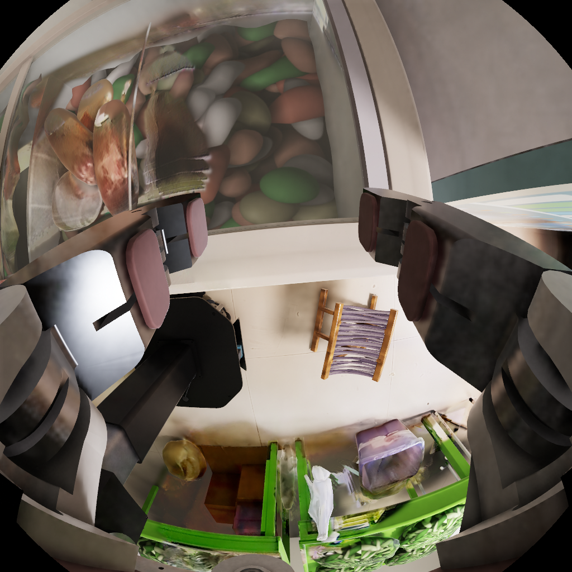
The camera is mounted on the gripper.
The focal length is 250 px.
Can you measure the purple waste bin at (398, 456) to point (452, 138), in centimetres?

172

Checking: how far is point (308, 325) from my camera right now, in centimetres?

119

Checking: how far is point (306, 419) from my camera right now, in centimetres?

130

I want to know how far point (186, 396) is from the camera. [centimetres]

98

Which has more distance from the camera: the yellowish sack at (185, 467) or the wooden stool at (361, 317)?

yellowish sack

